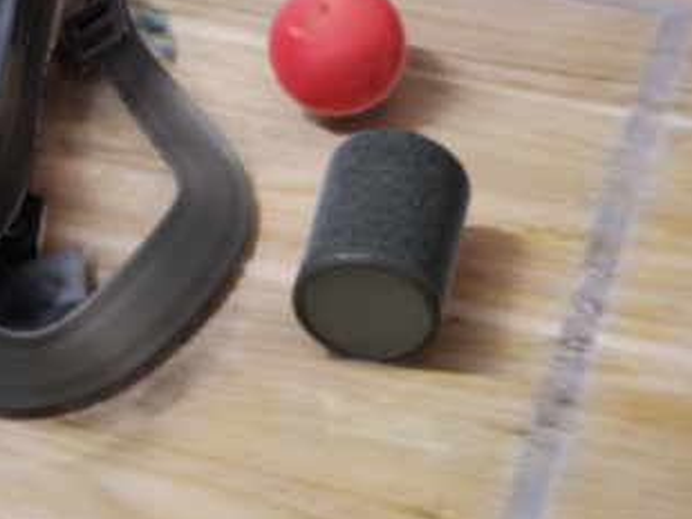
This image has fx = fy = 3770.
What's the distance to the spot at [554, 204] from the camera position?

205cm

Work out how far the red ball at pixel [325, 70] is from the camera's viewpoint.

205cm

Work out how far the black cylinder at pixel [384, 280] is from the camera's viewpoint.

192cm

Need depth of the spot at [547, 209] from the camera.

205cm

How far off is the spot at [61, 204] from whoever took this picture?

206cm

